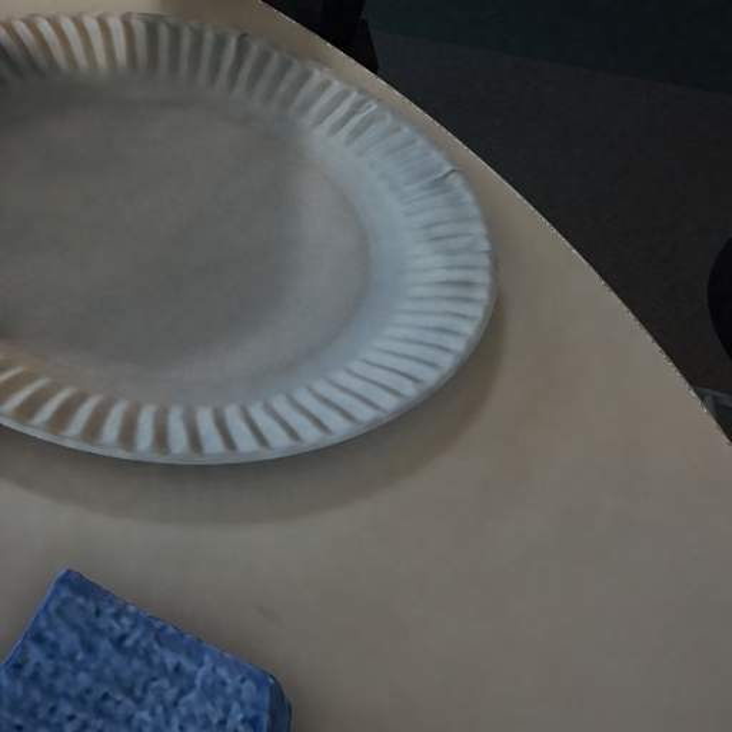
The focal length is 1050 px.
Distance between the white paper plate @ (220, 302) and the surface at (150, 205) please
4.9cm
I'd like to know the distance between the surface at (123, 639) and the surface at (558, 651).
12.0cm
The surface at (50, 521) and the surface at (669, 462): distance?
19.5cm
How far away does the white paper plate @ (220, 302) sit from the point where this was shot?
33.6cm
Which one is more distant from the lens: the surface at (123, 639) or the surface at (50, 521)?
the surface at (50, 521)
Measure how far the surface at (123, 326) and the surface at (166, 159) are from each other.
8.5cm
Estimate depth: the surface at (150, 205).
35.8cm
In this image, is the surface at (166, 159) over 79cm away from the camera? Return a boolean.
false
